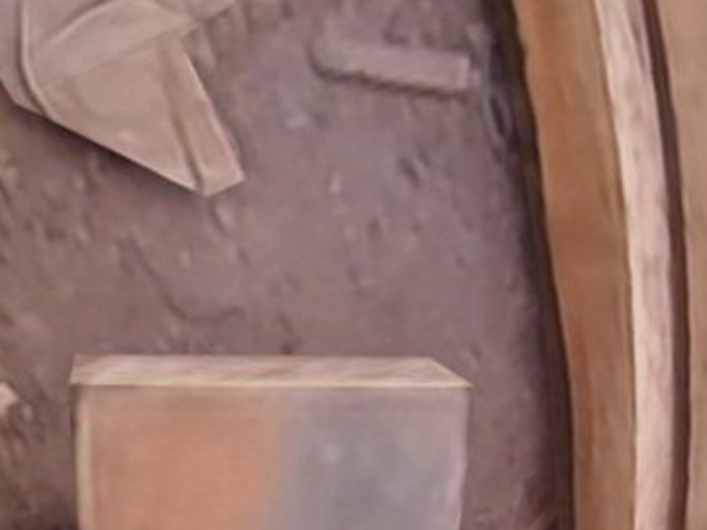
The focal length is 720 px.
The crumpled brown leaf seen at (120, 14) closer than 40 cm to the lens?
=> yes
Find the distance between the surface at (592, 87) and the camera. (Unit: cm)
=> 21.6 cm
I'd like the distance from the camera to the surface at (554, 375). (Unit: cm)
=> 27.4 cm
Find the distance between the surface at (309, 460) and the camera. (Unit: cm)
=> 10.6 cm
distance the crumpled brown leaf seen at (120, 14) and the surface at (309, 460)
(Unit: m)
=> 0.151 m
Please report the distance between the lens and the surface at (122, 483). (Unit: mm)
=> 101 mm
